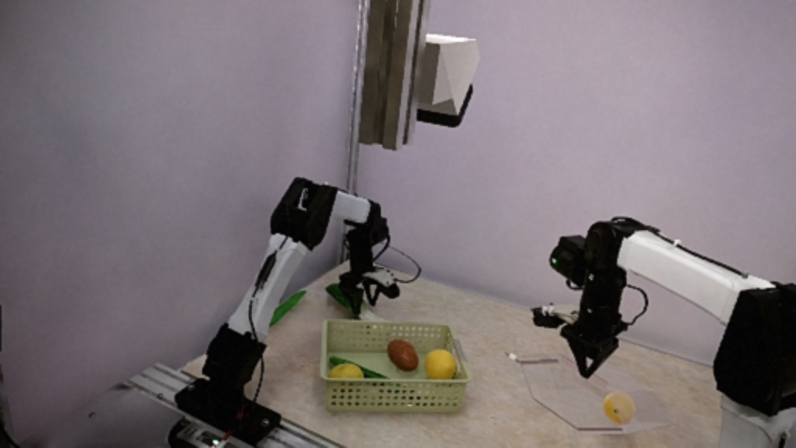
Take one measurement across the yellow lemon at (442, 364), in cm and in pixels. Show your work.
Physical size: about 6.6 cm
Edge pixels: (424, 364), (455, 364)
Size in the image = 455 - 424 = 31 px
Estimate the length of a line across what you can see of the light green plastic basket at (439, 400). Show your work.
Physical size: about 29.6 cm
Edge pixels: (320, 365), (467, 365)
Size in the image = 467 - 320 = 147 px
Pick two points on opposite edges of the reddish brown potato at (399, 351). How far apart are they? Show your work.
Physical size: about 8.2 cm
Edge pixels: (390, 342), (416, 368)
Size in the image = sqrt((416 - 390)^2 + (368 - 342)^2) = 37 px
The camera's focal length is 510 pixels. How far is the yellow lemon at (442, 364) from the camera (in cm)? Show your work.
Depth = focal length * physical size / size in the image = 510 * 6.6 / 31 = 108.6 cm
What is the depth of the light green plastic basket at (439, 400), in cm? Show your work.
Depth = focal length * physical size / size in the image = 510 * 29.6 / 147 = 102.7 cm
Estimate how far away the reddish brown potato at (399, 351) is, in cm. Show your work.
Depth = focal length * physical size / size in the image = 510 * 8.2 / 37 = 113.0 cm
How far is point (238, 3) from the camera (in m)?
1.04
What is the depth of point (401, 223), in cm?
161.1
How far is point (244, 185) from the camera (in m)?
1.20
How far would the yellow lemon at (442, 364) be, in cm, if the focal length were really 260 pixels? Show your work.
Depth = focal length * physical size / size in the image = 260 * 6.6 / 31 = 55.4 cm
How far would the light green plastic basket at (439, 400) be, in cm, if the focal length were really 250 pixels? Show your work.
Depth = focal length * physical size / size in the image = 250 * 29.6 / 147 = 50.3 cm
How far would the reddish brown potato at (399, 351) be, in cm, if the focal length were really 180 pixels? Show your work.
Depth = focal length * physical size / size in the image = 180 * 8.2 / 37 = 39.9 cm
